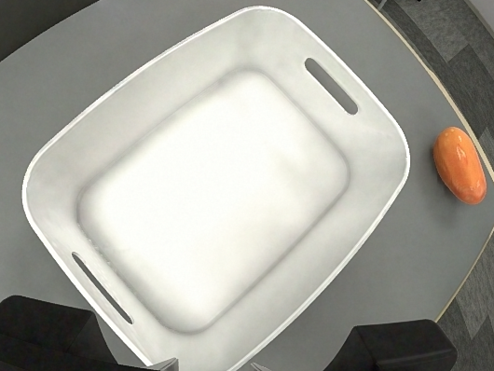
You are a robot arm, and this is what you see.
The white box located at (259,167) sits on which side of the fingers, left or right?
Confirmed: right.
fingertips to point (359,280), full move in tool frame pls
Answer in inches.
In gripper coordinates, the offset from the fingertips to point (359,280) is 6 inches to the right, 2 inches down and 6 inches forward.
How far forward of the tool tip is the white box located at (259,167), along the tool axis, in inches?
Something like 8 inches.
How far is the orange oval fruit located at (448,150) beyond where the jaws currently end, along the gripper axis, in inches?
8 inches.
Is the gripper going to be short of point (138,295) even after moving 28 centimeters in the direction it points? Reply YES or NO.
NO.
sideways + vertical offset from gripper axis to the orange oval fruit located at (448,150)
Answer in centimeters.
You'd move 28 centimeters to the right and 9 centimeters up.
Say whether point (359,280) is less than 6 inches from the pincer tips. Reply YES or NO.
NO.
